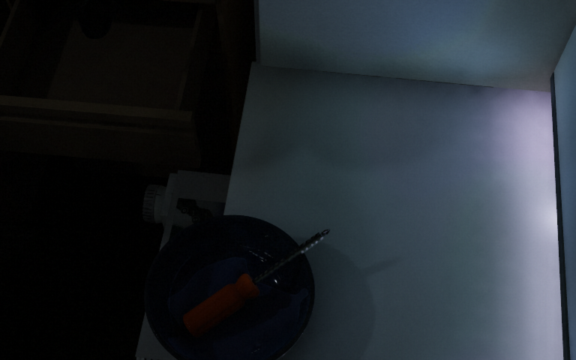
Prompt: Checking: how far is point 268,299 from my camera right now?
1) 0.51 meters
2) 0.87 meters
Response: 2

Prompt: I need to know if the orange screwdriver at 199,321 is closer than 1.3 meters to the camera.
1) Yes
2) No
Response: 1

Prompt: Say how far point 403,197 is from point 268,299.
1) 0.22 meters
2) 0.02 meters
3) 0.05 meters
4) 0.10 meters
Response: 1

Prompt: Distance of point 25,165 from the lens?
1) 1.69 meters
2) 1.04 meters
Response: 1

Prompt: Order point 154,220 and point 451,328 by distance to the camera: which is closest?
1) point 154,220
2) point 451,328
Response: 2

